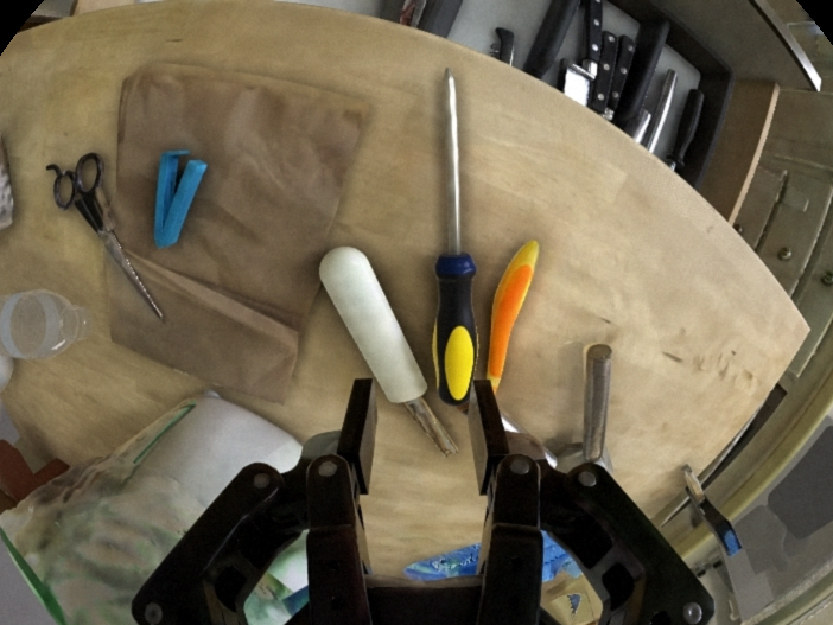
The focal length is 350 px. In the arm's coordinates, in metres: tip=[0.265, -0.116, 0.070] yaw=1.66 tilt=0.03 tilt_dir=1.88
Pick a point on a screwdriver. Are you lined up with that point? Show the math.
Screwdriver: pixel (459, 278)
Where the gripper would land: (417, 297)
Error right in the image ≈ 0.021 m
Error up in the image ≈ 0.022 m
Image right, in the arm's axes = (cos(yaw), sin(yaw)) = (cos(1.66), sin(1.66)) = (-0.089, 0.996)
Image up, in the arm's axes = (-sin(yaw), cos(yaw)) = (-0.996, -0.089)
Move = error right × image right + error up × image up = 0.021 × (-0.089, 0.996) + 0.022 × (-0.996, -0.089) = (-0.024, 0.019) m
New position = tip + move = (0.265, -0.116) + (-0.024, 0.019) = (0.241, -0.097) m
Distance to move = √((-0.024)² + 0.019²) = 0.031 m
Lined up (within 0.02 m)? 0.031 ≥ 0.02, so no
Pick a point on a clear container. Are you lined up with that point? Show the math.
Clear container: pixel (24, 330)
Where the gripper would land: (417, 297)
Error right in the image ≈ -0.308 m
Error up in the image ≈ 0.021 m, after correcting for the viewing angle (in raw pixels, the point is below the landing spot)
Image right, in the arm's axes = (cos(yaw), sin(yaw)) = (cos(1.66), sin(1.66)) = (-0.089, 0.996)
Image up, in the arm's axes = (-sin(yaw), cos(yaw)) = (-0.996, -0.089)
Move = error right × image right + error up × image up = -0.308 × (-0.089, 0.996) + 0.021 × (-0.996, -0.089) = (0.006, -0.309) m
New position = tip + move = (0.265, -0.116) + (0.006, -0.309) = (0.271, -0.425) m
Distance to move = √(0.006² + (-0.309)²) = 0.309 m
Lined up (within 0.02 m)? 0.309 ≥ 0.02, so no
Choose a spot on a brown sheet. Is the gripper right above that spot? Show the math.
Brown sheet: pixel (253, 252)
Where the gripper would land: (417, 297)
Error right in the image ≈ -0.098 m
Error up in the image ≈ 0.035 m
Image right, in the arm's axes = (cos(yaw), sin(yaw)) = (cos(1.66), sin(1.66)) = (-0.089, 0.996)
Image up, in the arm's axes = (-sin(yaw), cos(yaw)) = (-0.996, -0.089)
Move = error right × image right + error up × image up = -0.098 × (-0.089, 0.996) + 0.035 × (-0.996, -0.089) = (-0.026, -0.101) m
New position = tip + move = (0.265, -0.116) + (-0.026, -0.101) = (0.239, -0.217) m
Distance to move = √((-0.026)² + (-0.101)²) = 0.104 m
Lined up (within 0.02 m)? 0.104 ≥ 0.02, so no
